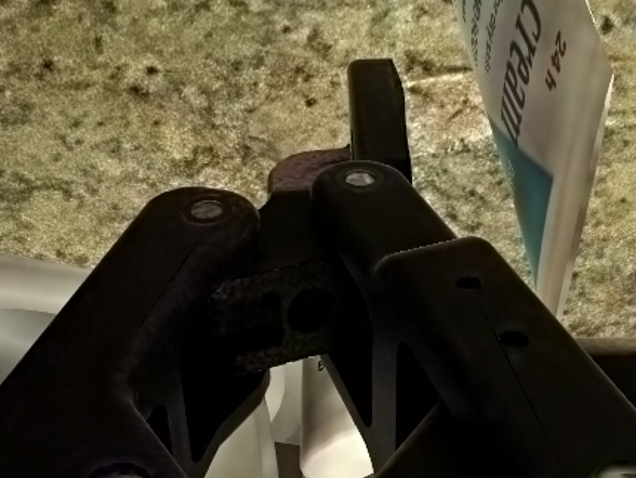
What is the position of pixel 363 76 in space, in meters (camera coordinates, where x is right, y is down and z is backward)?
(0.007, -0.025, -0.155)

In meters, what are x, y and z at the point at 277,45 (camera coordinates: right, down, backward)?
(-0.014, -0.070, -0.365)

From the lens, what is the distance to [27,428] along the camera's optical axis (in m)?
0.090

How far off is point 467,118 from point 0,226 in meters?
0.200

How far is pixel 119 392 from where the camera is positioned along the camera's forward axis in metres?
0.094

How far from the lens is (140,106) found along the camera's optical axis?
0.386 meters

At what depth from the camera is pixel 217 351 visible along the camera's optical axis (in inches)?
4.85

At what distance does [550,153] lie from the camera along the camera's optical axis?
163 mm

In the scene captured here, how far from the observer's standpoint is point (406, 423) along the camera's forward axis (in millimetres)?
110

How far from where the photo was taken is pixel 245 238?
117 millimetres

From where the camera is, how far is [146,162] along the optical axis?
16.01 inches

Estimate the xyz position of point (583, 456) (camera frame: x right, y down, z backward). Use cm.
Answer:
(2.0, 1.6, -8.0)

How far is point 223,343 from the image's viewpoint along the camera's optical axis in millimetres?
123
